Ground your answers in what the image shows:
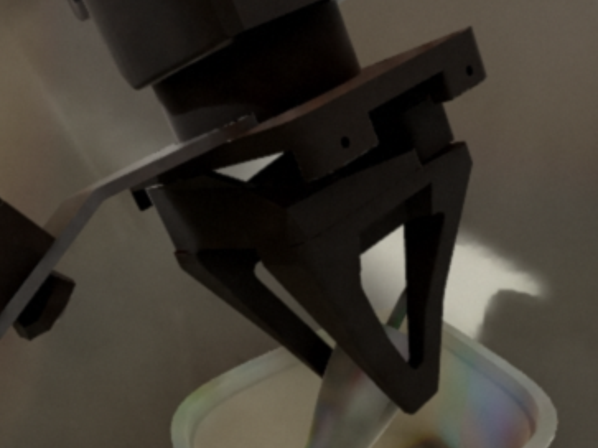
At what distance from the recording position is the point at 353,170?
0.167m

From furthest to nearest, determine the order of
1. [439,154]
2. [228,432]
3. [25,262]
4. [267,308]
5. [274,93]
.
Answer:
[228,432] > [267,308] > [439,154] > [274,93] > [25,262]

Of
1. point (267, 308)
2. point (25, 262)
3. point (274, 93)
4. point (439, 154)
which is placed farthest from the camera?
point (267, 308)

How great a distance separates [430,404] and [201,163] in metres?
0.152

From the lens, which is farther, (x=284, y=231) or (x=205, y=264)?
(x=205, y=264)

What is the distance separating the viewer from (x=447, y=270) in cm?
18.4

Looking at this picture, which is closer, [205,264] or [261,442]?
[205,264]

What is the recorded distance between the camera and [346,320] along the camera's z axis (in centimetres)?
15.5

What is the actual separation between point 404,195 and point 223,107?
5.1 centimetres

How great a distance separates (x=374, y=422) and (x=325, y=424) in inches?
0.60

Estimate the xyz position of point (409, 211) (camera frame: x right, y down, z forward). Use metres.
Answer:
(0.031, -0.003, 0.171)

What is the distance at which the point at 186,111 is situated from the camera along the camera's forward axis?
0.158 meters

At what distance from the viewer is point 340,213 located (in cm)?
14.5

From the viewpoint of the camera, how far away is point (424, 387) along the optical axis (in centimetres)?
18.7

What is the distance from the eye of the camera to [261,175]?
0.723ft

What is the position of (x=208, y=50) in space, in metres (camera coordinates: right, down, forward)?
(-0.021, -0.039, 0.139)

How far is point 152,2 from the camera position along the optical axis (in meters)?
0.140

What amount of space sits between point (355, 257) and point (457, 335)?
9.7 cm

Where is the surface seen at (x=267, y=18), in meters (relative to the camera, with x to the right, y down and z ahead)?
(-0.007, -0.044, 0.134)

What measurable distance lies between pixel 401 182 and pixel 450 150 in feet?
0.078

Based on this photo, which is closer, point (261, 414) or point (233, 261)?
point (233, 261)

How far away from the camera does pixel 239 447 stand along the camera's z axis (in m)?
0.225
